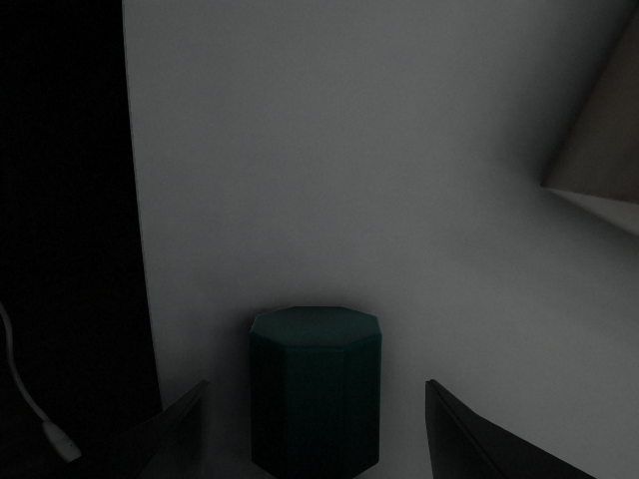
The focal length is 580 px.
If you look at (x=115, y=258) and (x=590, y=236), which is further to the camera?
(x=115, y=258)

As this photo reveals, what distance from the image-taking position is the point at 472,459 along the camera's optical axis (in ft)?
0.40

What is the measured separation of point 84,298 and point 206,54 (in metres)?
0.82

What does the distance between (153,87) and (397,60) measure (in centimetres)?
7.6

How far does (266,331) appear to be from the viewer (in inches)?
6.43

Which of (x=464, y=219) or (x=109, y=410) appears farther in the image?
(x=109, y=410)

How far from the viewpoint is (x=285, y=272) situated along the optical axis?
188mm

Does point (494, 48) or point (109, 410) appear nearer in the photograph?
point (494, 48)

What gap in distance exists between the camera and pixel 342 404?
15.4 centimetres

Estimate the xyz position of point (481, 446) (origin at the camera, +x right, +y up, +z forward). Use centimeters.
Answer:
(3.3, -4.3, 11.9)

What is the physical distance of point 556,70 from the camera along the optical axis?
17.7 centimetres

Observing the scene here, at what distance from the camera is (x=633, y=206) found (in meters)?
0.13

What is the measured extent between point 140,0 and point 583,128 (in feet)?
0.45

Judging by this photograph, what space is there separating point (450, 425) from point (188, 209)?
0.339ft

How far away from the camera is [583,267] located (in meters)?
0.19

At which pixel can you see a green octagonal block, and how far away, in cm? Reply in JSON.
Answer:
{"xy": [324, 391], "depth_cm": 15.4}

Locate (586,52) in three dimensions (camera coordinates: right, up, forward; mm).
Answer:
(82, 57, 177)

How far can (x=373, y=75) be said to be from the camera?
0.585ft
